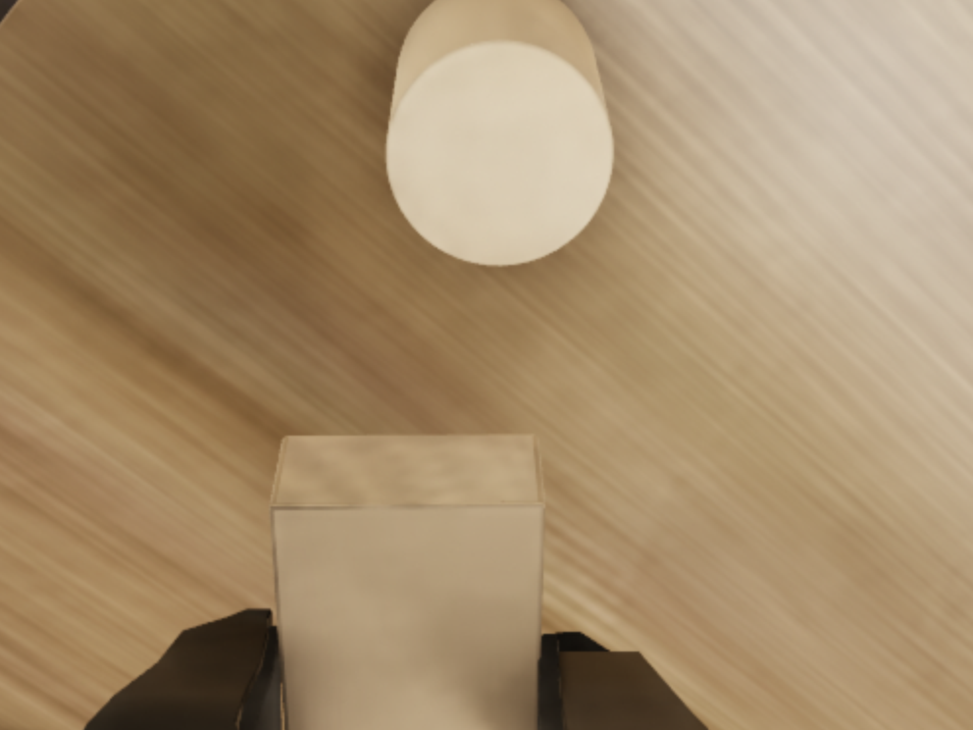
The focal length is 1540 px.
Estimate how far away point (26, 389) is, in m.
0.239
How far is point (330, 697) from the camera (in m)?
0.176
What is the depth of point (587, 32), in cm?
21.3
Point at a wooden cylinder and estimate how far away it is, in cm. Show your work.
Position in the image: (524, 142)
Edges: (388, 121), (610, 121)
Span in pixels = 610 - 388 = 222 px
True span ≈ 2.7 cm
Distance from the camera = focal length × true span / span in pixels = 1540 × 2.7 / 222 = 18.7 cm
